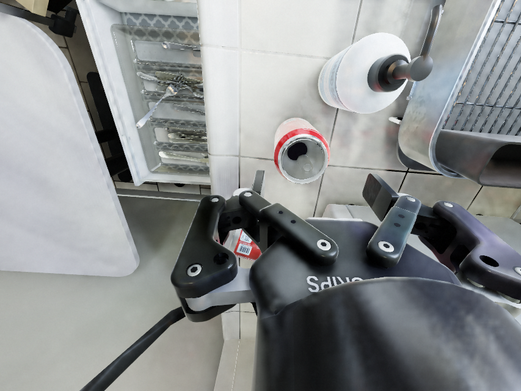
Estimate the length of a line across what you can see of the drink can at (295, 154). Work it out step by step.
Actual span ≈ 6.2 cm
Edges: (278, 172), (318, 132)
Span in the image = √((318 − 278)² + (172 − 132)²) = 57 px
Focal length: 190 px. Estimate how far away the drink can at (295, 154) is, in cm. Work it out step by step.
Distance = focal length × actual span / span in the image = 190 × 6.2 / 57 = 20.7 cm
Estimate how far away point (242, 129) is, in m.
0.31
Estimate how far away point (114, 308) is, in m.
0.68
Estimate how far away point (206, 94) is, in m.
0.28
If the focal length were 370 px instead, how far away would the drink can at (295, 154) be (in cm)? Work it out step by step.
Distance = focal length × actual span / span in the image = 370 × 6.2 / 57 = 40.2 cm
